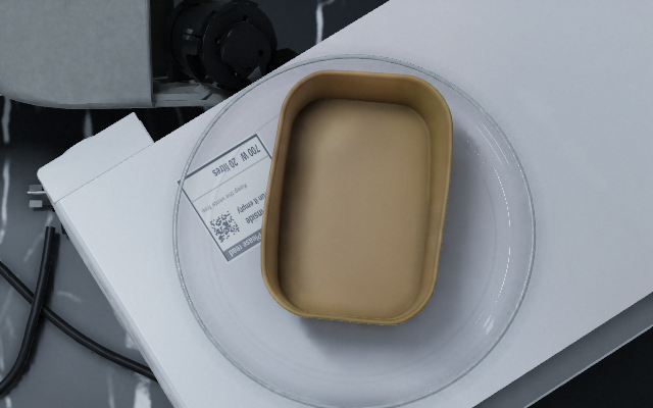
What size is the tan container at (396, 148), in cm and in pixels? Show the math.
True span ≈ 16.7 cm
Opposite edges: (342, 321), (370, 72)
Apparent span = √((370 − 342)² + (321 − 72)²) = 251 px
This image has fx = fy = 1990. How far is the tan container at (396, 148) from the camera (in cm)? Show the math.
Depth = focal length × true span ÷ apparent span = 1990 × 16.7 ÷ 251 = 132.4 cm
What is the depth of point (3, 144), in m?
1.620
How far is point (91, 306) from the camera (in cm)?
159.8
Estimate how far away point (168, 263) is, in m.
1.347
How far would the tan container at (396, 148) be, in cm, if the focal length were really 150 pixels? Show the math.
Depth = focal length × true span ÷ apparent span = 150 × 16.7 ÷ 251 = 10.0 cm
